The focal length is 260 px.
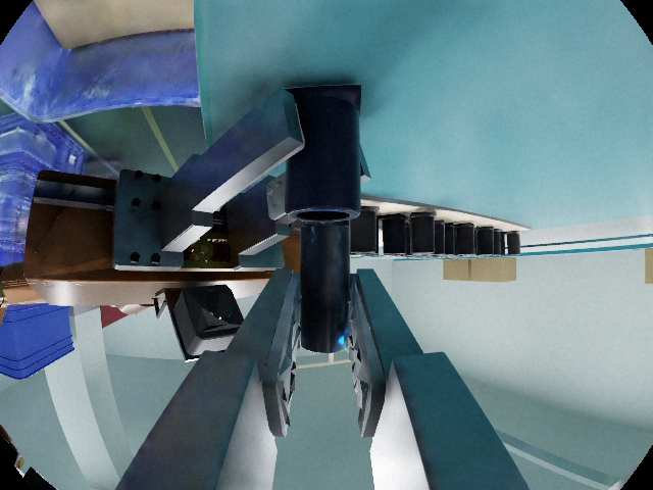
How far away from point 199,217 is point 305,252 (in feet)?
0.12

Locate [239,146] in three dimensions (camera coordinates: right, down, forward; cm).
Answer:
(-2.2, -2.4, 6.0)

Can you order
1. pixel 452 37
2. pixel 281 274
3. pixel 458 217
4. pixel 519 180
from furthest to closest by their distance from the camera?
pixel 458 217, pixel 519 180, pixel 281 274, pixel 452 37

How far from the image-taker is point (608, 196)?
0.12 meters

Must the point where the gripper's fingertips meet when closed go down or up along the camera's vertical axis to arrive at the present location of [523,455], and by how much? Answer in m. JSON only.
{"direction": "down", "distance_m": 1.138}

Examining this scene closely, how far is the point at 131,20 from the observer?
27.3cm

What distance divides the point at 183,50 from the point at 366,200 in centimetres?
47.7

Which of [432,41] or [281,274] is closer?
[432,41]

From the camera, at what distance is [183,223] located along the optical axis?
73 millimetres

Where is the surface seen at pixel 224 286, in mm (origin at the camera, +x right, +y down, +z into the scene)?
(-45, 18, 109)

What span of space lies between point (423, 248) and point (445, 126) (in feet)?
0.43

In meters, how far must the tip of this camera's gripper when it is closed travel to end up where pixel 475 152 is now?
0.09

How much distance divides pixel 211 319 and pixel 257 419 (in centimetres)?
7.2

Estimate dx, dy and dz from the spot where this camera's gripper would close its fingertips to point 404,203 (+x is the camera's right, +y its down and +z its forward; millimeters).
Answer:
(57, -44, 114)

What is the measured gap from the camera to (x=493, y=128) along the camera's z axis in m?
0.07

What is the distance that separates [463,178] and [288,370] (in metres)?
0.14

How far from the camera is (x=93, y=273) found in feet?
0.23

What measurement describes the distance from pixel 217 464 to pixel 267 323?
30 millimetres

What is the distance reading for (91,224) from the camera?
0.238 ft

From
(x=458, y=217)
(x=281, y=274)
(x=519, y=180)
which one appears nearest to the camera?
(x=281, y=274)

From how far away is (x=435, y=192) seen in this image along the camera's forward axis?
0.529ft

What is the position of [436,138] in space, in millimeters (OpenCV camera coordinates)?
(41, -40, 87)

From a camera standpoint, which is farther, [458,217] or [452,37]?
[458,217]

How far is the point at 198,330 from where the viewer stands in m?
0.09

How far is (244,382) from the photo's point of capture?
0.03 m

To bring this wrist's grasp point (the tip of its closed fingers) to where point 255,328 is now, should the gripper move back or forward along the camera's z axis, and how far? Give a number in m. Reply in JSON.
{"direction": "back", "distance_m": 0.028}

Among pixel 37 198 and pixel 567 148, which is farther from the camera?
pixel 567 148
